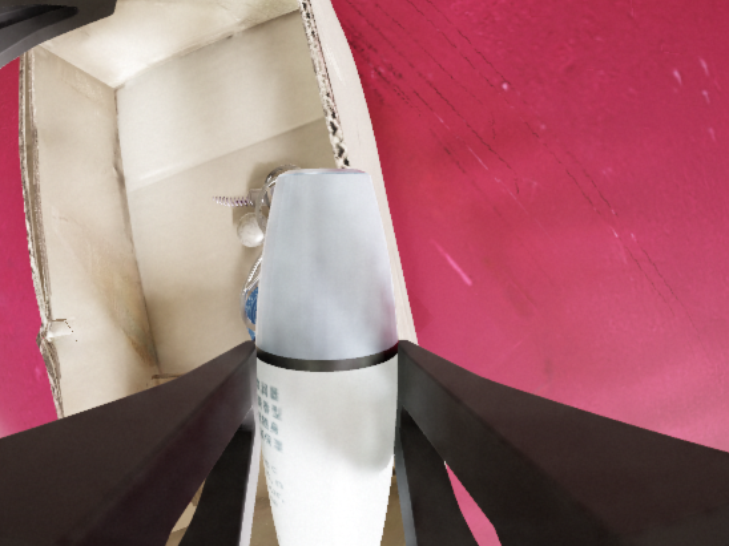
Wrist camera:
3D dist point (210,381) to point (145,193) (mm)	174
depth reading for point (145,193) (mm)	210
distance point (116,343) to point (8,13) (mm)	140
camera depth of point (116,343) (mm)	182
point (268,340) depth (mm)	85
